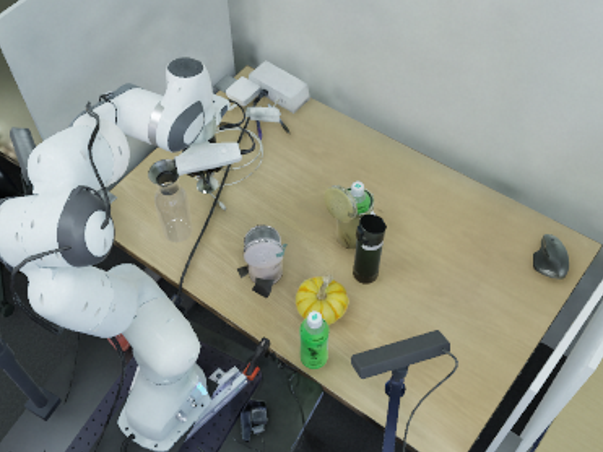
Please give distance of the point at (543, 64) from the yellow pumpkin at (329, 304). 0.76 m
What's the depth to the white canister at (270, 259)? 1.65 m
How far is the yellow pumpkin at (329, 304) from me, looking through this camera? 1.72 m
